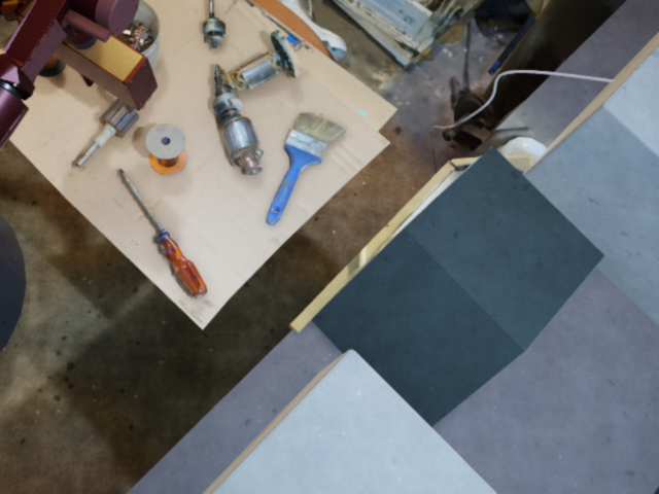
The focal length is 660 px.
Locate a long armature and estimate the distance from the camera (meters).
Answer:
(247,137), 1.037 meters

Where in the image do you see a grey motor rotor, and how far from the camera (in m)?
[116, 111], 1.019 m

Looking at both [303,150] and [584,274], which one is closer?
[584,274]

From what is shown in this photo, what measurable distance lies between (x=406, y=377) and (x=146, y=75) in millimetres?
488

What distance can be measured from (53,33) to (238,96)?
0.442 m

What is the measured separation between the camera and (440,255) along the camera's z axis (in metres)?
0.692

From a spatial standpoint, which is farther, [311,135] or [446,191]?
[311,135]

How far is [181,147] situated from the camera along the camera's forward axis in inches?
39.38

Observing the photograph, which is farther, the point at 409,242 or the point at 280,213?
the point at 280,213

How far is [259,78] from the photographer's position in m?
1.090

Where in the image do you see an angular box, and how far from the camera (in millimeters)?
[482, 294], 687 millimeters

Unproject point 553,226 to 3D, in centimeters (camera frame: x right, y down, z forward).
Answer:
(25.1, -2.3, 74.2)

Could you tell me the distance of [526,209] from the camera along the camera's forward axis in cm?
74.2

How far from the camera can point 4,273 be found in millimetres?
1399

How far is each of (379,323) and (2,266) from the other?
0.991 meters

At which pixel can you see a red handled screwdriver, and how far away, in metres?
(171, 253), 0.988 metres

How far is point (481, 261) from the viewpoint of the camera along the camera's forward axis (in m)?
0.701

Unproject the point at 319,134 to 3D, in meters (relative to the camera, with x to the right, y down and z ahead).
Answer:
(-0.016, -0.187, 1.099)

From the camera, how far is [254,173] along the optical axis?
41.25 inches

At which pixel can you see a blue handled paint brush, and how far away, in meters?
(305, 155), 1.089 meters

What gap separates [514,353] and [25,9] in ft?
2.283

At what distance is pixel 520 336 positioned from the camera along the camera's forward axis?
0.680 metres
